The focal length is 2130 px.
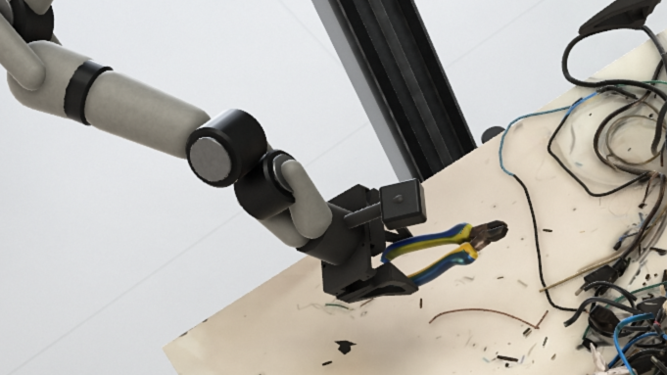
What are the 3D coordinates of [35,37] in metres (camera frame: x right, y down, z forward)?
(-0.303, -0.153, 2.168)

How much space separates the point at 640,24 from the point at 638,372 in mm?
355

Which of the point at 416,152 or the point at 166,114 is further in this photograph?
the point at 416,152

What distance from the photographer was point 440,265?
218.8cm

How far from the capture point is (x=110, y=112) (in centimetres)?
210.8

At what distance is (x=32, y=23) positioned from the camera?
2.155 metres

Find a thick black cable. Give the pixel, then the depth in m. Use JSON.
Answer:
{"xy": [664, 106], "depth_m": 2.221}

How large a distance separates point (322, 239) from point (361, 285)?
0.240ft

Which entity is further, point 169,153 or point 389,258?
point 389,258

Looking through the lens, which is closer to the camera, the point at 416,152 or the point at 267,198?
the point at 267,198

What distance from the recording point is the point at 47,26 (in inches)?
85.95

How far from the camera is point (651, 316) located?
6.885 ft

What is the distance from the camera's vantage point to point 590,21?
2.137 m

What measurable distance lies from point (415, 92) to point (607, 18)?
0.668 metres

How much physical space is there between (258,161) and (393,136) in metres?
0.766

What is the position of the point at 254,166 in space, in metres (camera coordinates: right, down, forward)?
(-0.078, -0.020, 2.096)

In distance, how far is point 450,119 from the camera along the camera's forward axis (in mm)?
2854

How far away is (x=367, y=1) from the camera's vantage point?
2.669 metres
